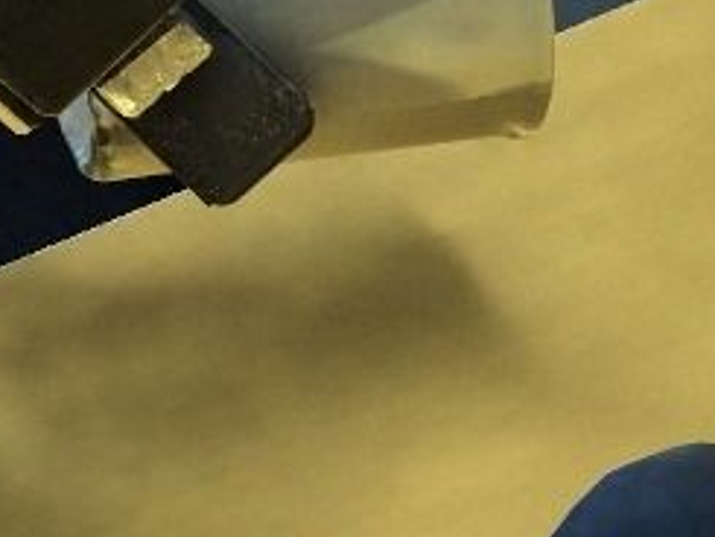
- Is it the case that the point at (51, 161) is closer to the camera than the point at (360, 62)? True or false?
- False
- Is the point at (345, 150) in excess of 32 cm from the lens? True or false?
- True
- Say the depth of the point at (503, 91). [centimeters] Roughly is fine.
- Roughly 59 cm
- Would you say the point at (188, 129) lies more than 30 cm from where the camera is? True or false?
- True
- How far away from the viewer does the point at (325, 115) sit in centimeters? Roughly is fine.
- Roughly 58 cm
- Could you work out the distance between the point at (51, 161) and the point at (188, 129) in centimeters? Roughly is fine.
- Roughly 36 cm
